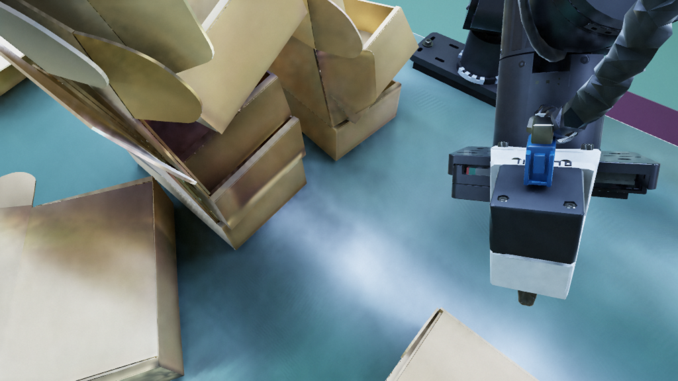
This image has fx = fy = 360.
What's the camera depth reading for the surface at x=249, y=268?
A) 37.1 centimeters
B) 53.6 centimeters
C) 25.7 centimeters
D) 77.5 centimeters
A
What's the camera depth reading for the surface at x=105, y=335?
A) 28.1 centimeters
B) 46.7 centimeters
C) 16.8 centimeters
A
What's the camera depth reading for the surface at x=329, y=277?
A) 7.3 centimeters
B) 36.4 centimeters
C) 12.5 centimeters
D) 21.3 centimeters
B
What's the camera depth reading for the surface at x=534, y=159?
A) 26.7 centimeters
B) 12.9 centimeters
B
